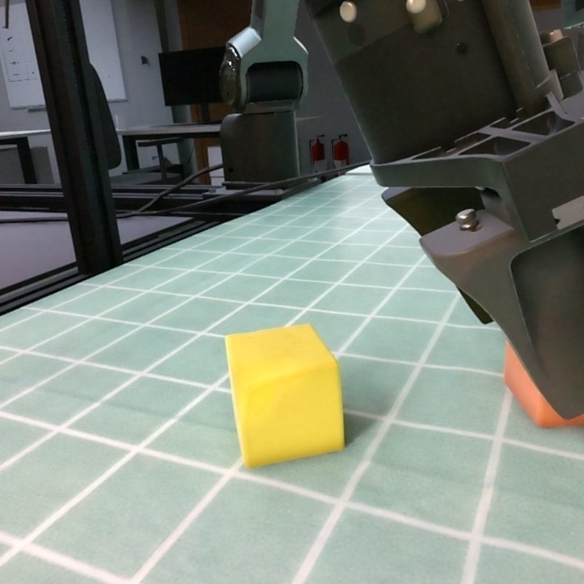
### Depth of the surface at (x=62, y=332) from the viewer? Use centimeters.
About 31.4 cm

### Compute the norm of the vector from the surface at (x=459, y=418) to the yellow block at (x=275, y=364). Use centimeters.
About 7.3 cm

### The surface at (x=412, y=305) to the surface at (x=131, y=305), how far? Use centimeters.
About 17.1 cm

